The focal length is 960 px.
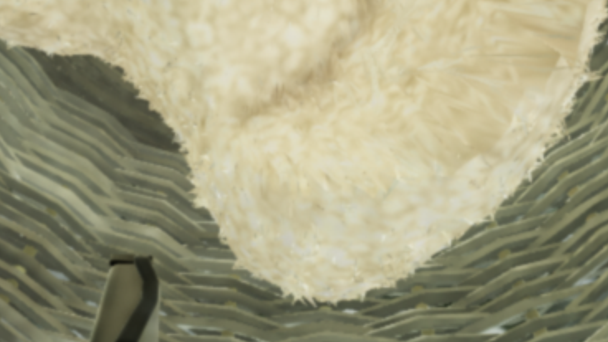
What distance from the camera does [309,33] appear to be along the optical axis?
0.662ft

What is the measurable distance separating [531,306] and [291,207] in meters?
0.08

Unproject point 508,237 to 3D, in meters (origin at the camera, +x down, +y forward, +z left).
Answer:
(0.017, 0.251, -0.053)

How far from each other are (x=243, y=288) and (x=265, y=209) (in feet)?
0.21

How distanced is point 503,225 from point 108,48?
0.11 metres

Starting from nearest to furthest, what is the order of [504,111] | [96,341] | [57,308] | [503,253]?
[96,341] < [504,111] < [57,308] < [503,253]

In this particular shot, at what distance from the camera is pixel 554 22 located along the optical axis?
16.0 centimetres

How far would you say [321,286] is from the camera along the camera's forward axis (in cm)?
19.5

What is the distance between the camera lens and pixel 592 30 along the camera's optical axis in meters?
0.16

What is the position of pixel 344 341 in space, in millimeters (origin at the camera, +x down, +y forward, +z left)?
(42, 234, -10)

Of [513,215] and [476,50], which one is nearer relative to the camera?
[476,50]

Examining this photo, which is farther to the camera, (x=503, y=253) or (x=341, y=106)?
(x=503, y=253)

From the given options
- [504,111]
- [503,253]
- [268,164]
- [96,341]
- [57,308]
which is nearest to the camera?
[96,341]

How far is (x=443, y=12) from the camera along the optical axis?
186 millimetres

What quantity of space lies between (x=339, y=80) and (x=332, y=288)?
0.140 feet

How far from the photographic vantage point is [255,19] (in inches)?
7.77

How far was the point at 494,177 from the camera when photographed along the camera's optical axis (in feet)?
0.54

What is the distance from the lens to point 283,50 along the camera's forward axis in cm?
20.1

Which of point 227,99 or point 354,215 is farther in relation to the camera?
point 227,99

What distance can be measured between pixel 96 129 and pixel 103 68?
19 millimetres

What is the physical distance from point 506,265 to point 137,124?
115 mm

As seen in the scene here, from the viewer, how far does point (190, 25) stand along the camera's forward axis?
0.19 metres

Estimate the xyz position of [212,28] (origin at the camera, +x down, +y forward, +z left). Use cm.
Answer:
(-2.9, 19.5, 1.9)
